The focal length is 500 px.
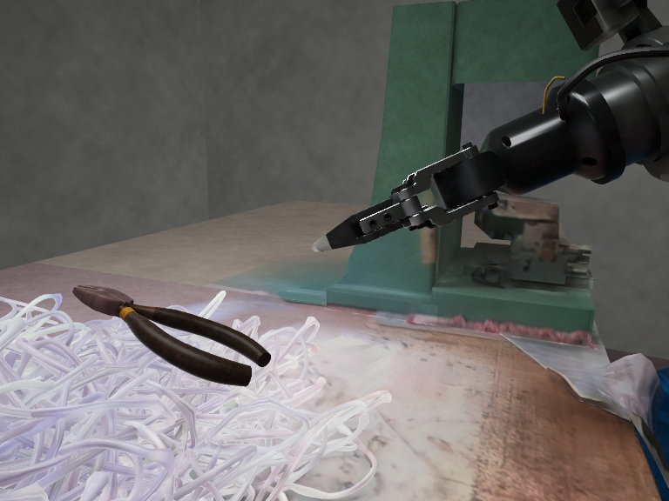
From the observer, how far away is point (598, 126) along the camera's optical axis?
0.30m

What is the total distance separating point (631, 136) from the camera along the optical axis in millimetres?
302

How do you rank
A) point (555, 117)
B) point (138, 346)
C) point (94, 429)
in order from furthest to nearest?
point (138, 346)
point (555, 117)
point (94, 429)

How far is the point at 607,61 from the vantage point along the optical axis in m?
0.27

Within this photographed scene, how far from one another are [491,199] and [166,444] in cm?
23.1

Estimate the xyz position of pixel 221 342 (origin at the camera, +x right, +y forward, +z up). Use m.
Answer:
(-0.080, 0.352, -0.065)

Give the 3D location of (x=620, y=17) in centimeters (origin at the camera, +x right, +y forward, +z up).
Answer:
(17.5, 30.5, 14.3)

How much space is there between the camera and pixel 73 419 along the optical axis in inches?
10.14

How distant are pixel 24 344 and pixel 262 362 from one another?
0.476ft

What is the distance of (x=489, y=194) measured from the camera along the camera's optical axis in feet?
0.98

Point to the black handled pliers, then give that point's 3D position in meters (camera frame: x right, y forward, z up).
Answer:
[105,300], at (-0.148, 0.323, -0.032)

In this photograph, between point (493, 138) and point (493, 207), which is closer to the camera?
point (493, 207)

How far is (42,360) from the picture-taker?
0.30m

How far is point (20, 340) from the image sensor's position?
30.8 cm

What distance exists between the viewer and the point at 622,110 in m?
0.30

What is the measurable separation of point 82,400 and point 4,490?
0.156 feet

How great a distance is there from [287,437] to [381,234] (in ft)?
0.53

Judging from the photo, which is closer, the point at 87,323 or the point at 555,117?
the point at 555,117
